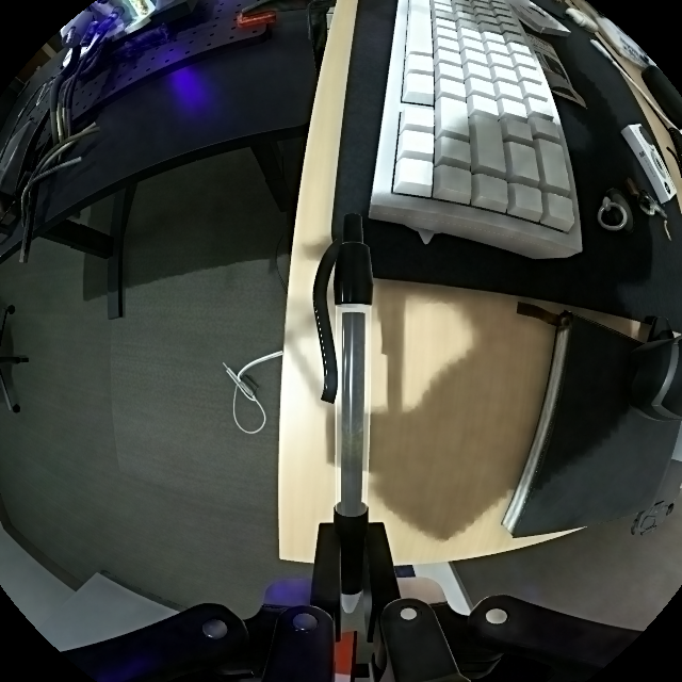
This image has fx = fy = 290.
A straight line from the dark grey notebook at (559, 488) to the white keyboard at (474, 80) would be 10 inches long.
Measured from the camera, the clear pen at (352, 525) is 3 inches away.
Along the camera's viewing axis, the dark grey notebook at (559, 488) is 5 inches out.
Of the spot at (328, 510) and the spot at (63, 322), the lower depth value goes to the spot at (328, 510).
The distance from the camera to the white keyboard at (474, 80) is 4 inches.
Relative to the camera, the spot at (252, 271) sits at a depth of 35 inches.
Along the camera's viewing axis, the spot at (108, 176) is 7 inches out.
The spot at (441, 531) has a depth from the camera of 6 inches.
